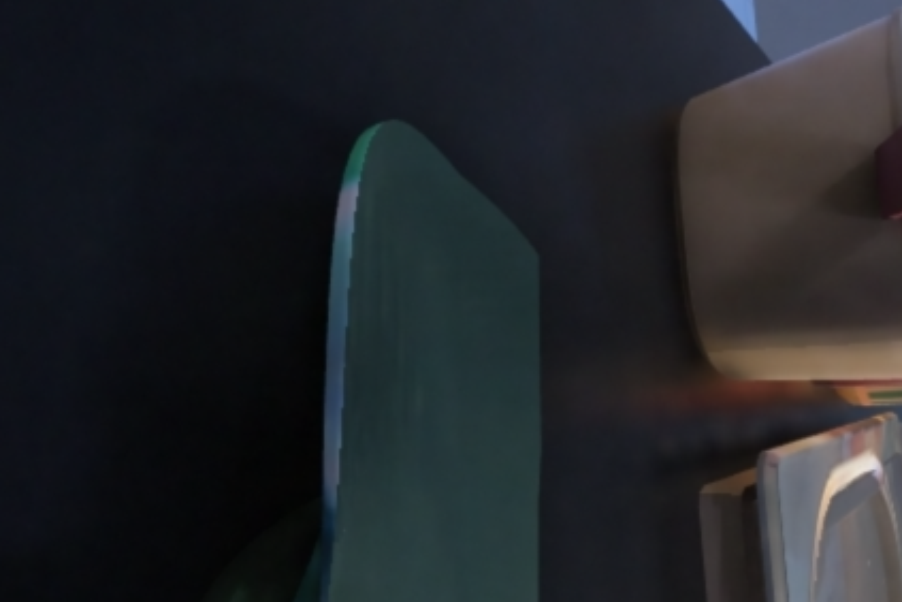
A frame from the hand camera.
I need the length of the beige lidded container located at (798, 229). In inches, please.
Roughly 3.7 inches
